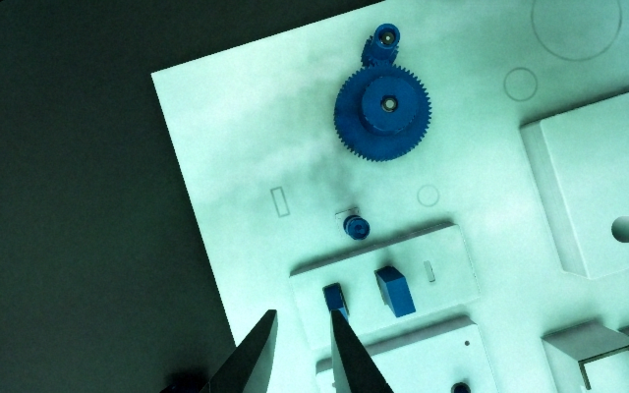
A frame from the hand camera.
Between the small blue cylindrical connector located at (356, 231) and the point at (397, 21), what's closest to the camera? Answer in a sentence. In the comparison between the small blue cylindrical connector located at (356, 231) and the point at (397, 21), the closer to the camera is the small blue cylindrical connector located at (356, 231).
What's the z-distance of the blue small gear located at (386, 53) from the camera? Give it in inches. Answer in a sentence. The blue small gear located at (386, 53) has a depth from the camera of 4.7 inches.
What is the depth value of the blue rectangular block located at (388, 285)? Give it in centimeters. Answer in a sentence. The blue rectangular block located at (388, 285) lies at roughly 11.1 centimeters from the camera.
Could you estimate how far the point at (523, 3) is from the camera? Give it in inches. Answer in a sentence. The distance from the camera to the point at (523, 3) is 5.4 inches.
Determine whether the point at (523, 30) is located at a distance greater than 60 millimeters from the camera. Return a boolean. true
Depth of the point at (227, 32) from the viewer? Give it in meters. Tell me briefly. The depth of the point at (227, 32) is 0.143 meters.
